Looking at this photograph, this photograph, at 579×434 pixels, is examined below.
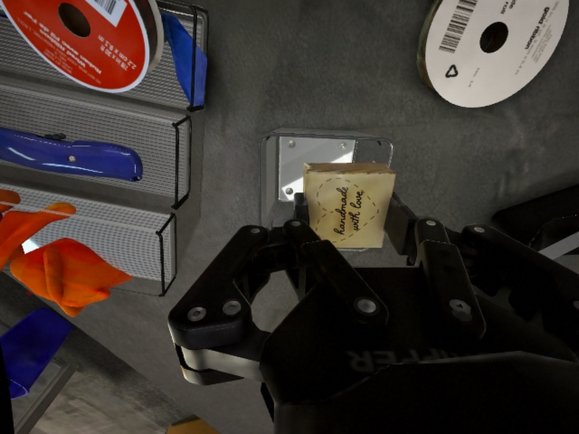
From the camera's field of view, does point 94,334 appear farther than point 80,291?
Yes

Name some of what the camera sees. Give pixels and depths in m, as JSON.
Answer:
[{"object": "small tan wooden block", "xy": [353, 218], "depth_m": 0.161}]

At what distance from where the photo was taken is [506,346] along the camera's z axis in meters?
0.069

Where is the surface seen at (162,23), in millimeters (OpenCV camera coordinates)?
(-100, -152, 209)

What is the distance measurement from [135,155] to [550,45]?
1.128 ft

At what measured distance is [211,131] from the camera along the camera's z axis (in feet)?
0.878

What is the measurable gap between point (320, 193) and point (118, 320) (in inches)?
16.47

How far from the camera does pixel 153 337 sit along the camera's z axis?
0.428 meters

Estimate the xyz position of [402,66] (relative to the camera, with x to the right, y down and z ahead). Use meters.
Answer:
(0.099, -0.133, 0.235)

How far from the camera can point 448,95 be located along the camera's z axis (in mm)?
225

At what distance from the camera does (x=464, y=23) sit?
0.201m

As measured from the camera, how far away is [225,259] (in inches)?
3.88

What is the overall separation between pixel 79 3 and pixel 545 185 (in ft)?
1.434

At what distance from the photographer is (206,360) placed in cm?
7.8

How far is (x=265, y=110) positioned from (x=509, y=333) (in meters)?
0.243

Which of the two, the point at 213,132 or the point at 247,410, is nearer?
the point at 213,132

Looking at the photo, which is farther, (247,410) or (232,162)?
(247,410)

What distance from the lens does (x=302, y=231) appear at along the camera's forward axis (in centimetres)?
11.6
